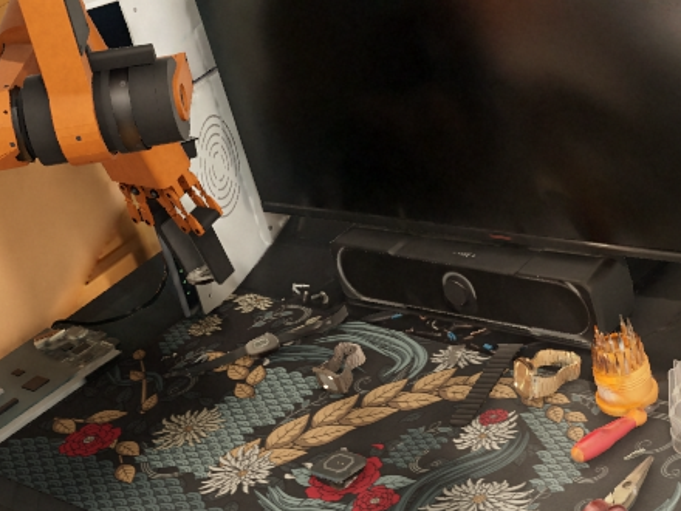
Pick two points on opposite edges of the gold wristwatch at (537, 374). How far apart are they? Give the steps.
Actual size ≈ 6.7 cm
Opposite edges: (514, 383), (580, 360)
Size in the image = √((580 − 514)² + (383 − 360)²) = 70 px
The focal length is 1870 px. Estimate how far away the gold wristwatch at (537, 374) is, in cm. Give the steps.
Distance = focal length × actual size / size in the image = 1870 × 6.7 / 70 = 179.0 cm
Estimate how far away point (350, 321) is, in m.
1.90
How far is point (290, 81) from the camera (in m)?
1.83
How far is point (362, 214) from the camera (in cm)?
188.2
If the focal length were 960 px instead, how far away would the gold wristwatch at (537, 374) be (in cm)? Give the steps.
Distance = focal length × actual size / size in the image = 960 × 6.7 / 70 = 91.9 cm
